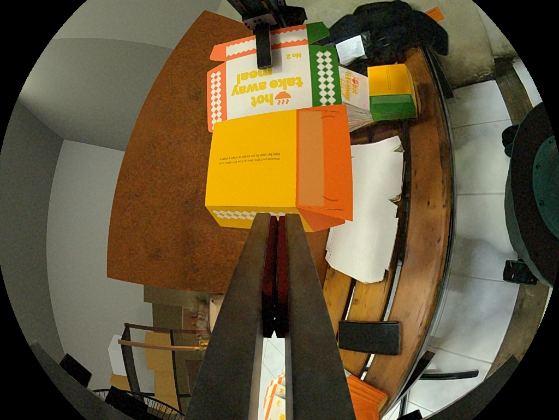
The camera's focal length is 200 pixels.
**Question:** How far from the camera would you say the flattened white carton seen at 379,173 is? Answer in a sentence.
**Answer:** The flattened white carton seen at 379,173 lies at roughly 400 mm from the camera.

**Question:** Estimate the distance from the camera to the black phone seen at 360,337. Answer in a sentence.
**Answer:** The black phone seen at 360,337 appears at a camera distance of 349 mm.

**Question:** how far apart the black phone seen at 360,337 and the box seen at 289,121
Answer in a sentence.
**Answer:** Between the black phone seen at 360,337 and the box seen at 289,121, the distance is 444 mm.

